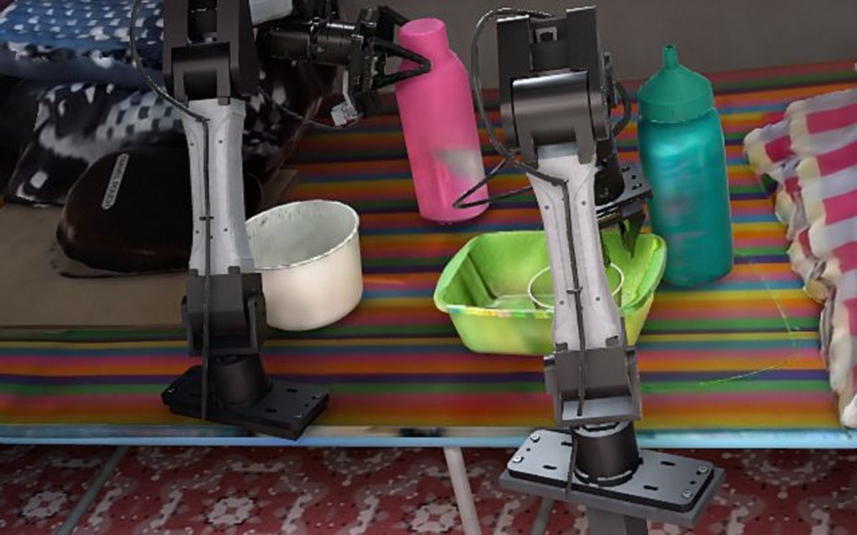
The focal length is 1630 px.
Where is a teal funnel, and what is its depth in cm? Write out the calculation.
Position in the image: (672, 88)
Edges: (646, 118), (693, 72)
Size in the image = √((693 − 646)² + (118 − 72)²) = 66 px
Actual size ≈ 7.3 cm
Depth = focal length × actual size / size in the image = 1630 × 7.3 / 66 = 180.3 cm
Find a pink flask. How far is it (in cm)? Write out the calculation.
Position in the image: (442, 111)
Edges: (420, 18), (455, 223)
Size in the image = √((455 − 420)² + (223 − 18)²) = 208 px
Actual size ≈ 27.2 cm
Depth = focal length × actual size / size in the image = 1630 × 27.2 / 208 = 213.2 cm
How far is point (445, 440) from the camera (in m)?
1.751
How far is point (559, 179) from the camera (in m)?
1.457
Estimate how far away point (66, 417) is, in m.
1.919
